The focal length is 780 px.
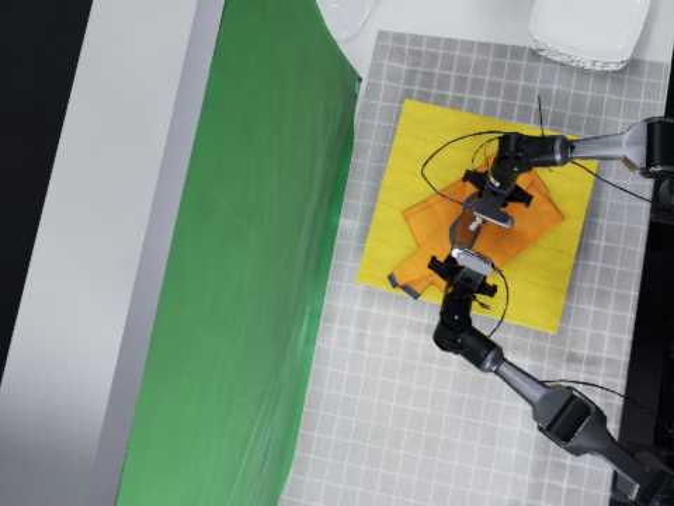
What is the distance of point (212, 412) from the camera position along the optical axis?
1.181m

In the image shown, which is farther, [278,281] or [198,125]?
[278,281]

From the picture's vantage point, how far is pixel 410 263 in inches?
64.88

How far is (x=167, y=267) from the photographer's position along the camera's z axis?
931 mm

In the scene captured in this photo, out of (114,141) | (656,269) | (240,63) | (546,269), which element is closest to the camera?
(240,63)

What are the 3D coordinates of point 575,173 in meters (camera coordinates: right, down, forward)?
(0.503, -0.168, 1.627)

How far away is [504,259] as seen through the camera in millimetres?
1618

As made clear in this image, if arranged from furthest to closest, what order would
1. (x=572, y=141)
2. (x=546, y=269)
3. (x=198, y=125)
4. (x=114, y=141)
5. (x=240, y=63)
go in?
(x=114, y=141)
(x=546, y=269)
(x=572, y=141)
(x=240, y=63)
(x=198, y=125)

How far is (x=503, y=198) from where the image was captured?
4.893ft

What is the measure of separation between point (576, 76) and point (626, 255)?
0.419 metres

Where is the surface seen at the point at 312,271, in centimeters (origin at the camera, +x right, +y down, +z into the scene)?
(-5.3, 4.1, 170.9)

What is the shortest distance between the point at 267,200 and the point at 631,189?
86.4 centimetres

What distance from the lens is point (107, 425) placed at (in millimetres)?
920

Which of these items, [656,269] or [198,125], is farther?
[656,269]

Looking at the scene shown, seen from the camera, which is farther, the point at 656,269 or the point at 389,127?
the point at 656,269

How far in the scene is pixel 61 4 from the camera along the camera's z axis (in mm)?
2844

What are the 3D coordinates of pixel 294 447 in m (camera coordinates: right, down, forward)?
(-0.094, 0.427, 1.726)

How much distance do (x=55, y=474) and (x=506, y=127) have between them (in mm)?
1273

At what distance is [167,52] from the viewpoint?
1918mm

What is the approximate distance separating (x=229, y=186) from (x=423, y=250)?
65.3 cm

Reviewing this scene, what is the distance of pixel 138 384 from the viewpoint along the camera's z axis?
921 mm

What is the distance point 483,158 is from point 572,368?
0.490 meters

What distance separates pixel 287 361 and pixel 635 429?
110.5 centimetres
